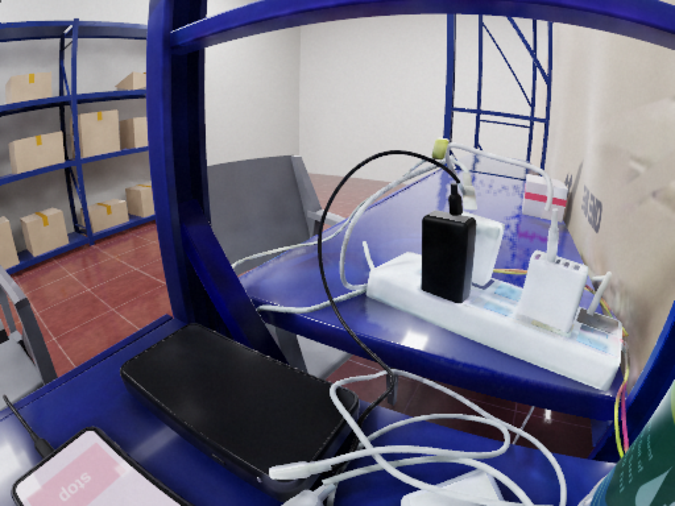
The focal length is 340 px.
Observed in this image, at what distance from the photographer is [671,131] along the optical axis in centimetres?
17.1

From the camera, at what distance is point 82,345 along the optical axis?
1312mm

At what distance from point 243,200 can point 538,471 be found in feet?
3.052

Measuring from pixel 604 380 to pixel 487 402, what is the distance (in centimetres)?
112.3

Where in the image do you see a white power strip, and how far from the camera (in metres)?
(538, 347), 0.215 metres

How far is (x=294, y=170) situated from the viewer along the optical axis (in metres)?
1.059

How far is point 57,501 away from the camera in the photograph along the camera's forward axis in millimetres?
94

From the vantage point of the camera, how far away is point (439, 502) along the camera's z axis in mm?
110

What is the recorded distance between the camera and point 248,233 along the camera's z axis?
96.4cm

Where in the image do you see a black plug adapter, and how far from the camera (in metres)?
(442,278), 0.256 metres

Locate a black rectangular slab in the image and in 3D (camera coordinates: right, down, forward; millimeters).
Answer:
[239,432], at (-48, 88, 148)

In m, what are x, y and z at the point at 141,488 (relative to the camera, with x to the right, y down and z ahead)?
(-0.092, 0.111, 0.117)

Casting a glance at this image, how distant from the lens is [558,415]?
101.4 centimetres

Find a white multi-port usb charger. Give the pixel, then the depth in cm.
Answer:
(555, 299), 20.6 cm

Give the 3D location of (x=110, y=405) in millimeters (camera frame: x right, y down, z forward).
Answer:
(-146, 98, 172)

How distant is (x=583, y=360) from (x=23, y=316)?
949mm

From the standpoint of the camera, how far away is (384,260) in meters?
0.401

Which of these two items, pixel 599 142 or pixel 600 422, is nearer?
pixel 600 422

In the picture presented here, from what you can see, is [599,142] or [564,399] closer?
[564,399]

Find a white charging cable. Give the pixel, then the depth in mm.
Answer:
[290,473], 126 mm

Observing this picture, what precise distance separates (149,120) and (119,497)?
25.3 centimetres
